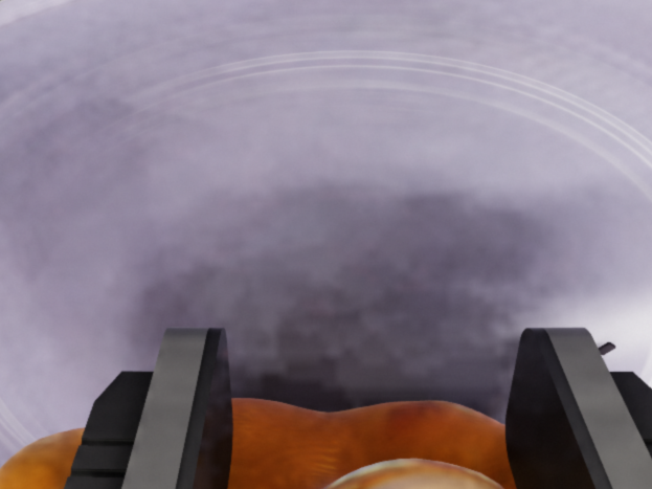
(1) Checking: how far is the spot at <629, 156> from my camera right now in millimetres?
Solution: about 119 mm
(2) Checking: how far is the spot at <556, 393> from my camera right now in millimetres?
Solution: about 84 mm
(3) Checking: how far is the spot at <530, 225> from my camera right now in millimetres?
Solution: about 128 mm
